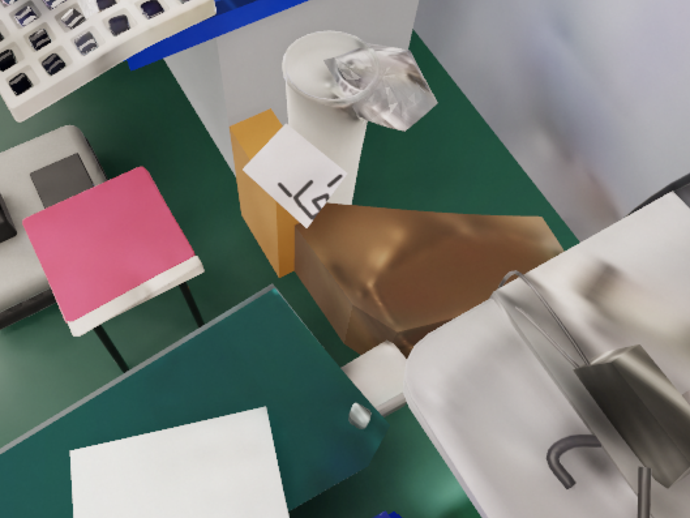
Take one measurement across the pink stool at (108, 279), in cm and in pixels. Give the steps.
Actual span ≈ 31.1 cm
Endpoints: (57, 303), (188, 243)
Span in the image = √((188 − 57)² + (303 − 243)²) = 144 px
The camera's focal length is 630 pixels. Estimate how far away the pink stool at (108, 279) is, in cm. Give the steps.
Distance = focal length × actual span ÷ span in the image = 630 × 31.1 ÷ 144 = 136.1 cm
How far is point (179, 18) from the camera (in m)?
1.291
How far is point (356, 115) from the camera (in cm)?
152.1
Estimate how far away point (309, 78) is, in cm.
152.3
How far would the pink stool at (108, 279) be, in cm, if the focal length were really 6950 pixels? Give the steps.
Distance = focal length × actual span ÷ span in the image = 6950 × 31.1 ÷ 144 = 1501.0 cm
